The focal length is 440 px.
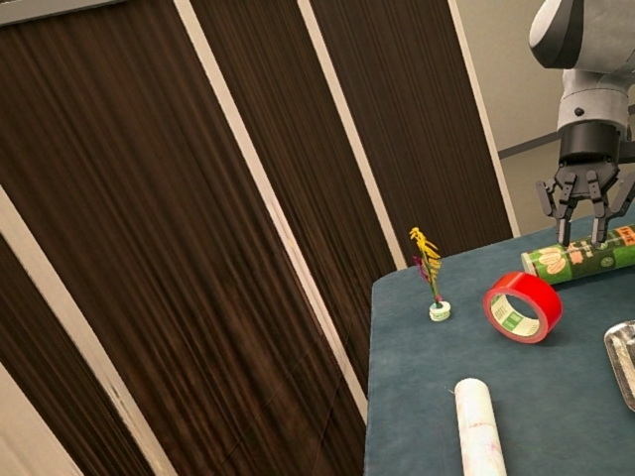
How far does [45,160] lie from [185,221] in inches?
10.34

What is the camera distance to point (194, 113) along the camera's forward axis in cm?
89.6

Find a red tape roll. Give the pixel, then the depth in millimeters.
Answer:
(518, 323), 700 millimeters

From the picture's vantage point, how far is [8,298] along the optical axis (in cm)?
51.1

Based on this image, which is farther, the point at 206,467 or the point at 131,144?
the point at 206,467

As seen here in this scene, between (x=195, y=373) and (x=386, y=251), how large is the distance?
2.595ft

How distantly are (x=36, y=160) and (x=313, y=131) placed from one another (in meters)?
0.703

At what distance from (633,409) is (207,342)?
28.88 inches

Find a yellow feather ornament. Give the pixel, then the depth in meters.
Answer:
(439, 311), 0.810 meters

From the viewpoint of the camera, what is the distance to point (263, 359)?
1.008 m

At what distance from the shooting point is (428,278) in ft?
2.638

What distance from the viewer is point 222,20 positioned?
100.3 centimetres

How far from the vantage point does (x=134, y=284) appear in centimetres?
83.5

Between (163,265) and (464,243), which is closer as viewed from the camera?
(163,265)

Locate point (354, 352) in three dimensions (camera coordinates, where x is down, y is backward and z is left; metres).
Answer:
(0.323, -1.230, -0.105)

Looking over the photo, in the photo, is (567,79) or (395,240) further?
(395,240)

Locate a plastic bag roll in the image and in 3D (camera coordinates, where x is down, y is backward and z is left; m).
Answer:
(481,439), at (0.229, -0.496, -0.187)

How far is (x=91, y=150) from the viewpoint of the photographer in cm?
78.9

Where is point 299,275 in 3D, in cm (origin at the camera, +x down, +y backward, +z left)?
(8.8, -103.5, 4.4)

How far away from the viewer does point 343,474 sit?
3.806 ft
